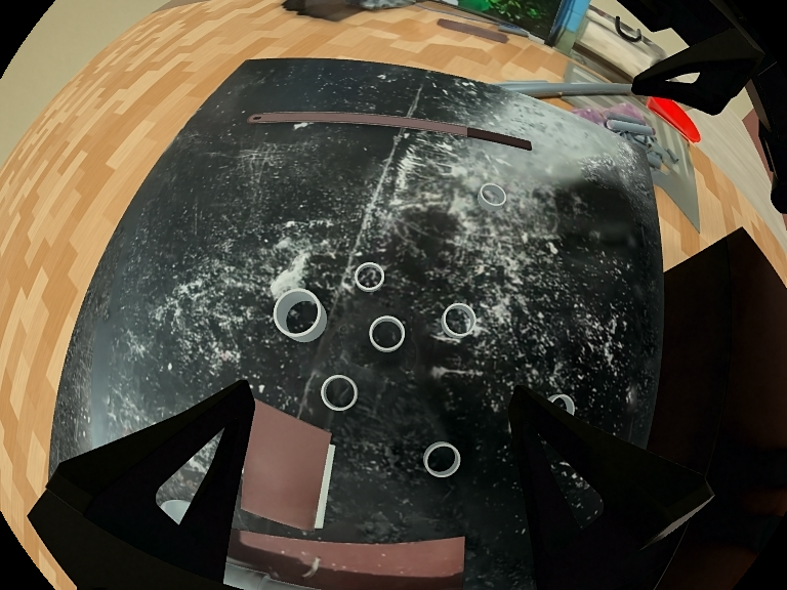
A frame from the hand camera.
How far is the long mauve-brown strip seen at 356,118 from where the fingertips are, in inches? approx. 9.1 inches
Where does the reddish-brown rectangular plate seen at 303,475 sit relative to the end effector, in its frame, along all three axes, in inches? 1.9 inches left; 3.1 inches down; 0.5 inches forward
Along the hand's own axes, what displacement gets it to the surface at 335,116, in inches? 1.7 inches left; 4.6 inches up; 8.0 inches forward
Looking at this frame, should the TCP go left to align with the surface at 694,318? Answer yes or no. no
Relative move from jaws to the surface at 295,119, in inches? 3.2 inches left; 4.6 inches up; 8.0 inches forward
